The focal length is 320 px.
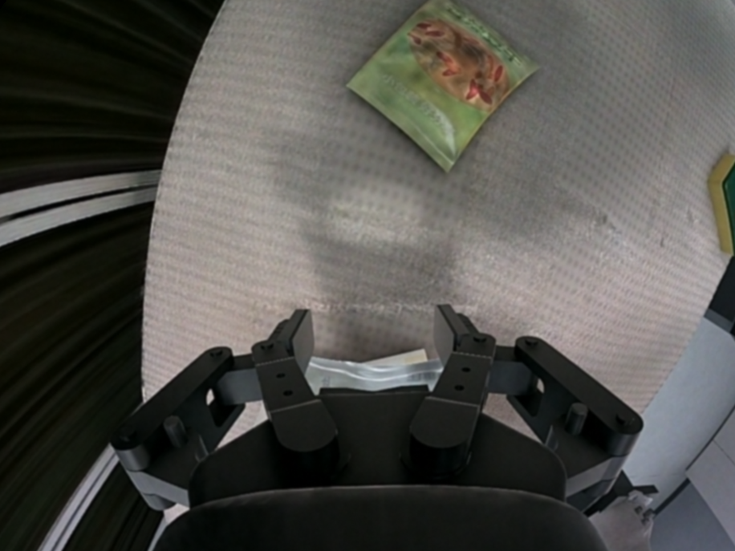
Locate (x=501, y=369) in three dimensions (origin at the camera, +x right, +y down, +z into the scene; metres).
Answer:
(0.047, 0.033, 0.102)

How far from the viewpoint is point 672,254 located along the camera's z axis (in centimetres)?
22.4

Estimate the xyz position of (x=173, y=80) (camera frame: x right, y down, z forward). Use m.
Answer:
(-0.354, -0.356, 0.435)

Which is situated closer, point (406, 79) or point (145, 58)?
point (406, 79)

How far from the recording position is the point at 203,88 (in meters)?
0.191

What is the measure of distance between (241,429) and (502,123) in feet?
1.203

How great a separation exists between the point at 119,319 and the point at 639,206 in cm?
77.6

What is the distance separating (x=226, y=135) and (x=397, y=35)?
138 millimetres

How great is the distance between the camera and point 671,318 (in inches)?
9.73

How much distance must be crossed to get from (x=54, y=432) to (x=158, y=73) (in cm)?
62.2

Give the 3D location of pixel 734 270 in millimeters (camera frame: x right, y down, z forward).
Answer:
(590, -14, 268)

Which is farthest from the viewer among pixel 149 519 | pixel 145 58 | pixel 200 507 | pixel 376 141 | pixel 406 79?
pixel 149 519

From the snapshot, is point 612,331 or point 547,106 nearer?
point 547,106

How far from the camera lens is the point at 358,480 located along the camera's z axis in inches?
2.10

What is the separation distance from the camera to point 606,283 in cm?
23.5

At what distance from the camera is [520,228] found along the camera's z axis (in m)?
0.223

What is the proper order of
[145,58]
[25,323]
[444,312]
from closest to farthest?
[444,312]
[25,323]
[145,58]

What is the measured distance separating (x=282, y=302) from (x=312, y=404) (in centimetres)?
18.7

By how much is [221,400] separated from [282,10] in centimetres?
24.9

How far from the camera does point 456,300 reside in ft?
0.794

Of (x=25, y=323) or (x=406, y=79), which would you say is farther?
(x=25, y=323)

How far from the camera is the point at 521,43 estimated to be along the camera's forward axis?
176 mm

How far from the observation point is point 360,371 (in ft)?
0.505
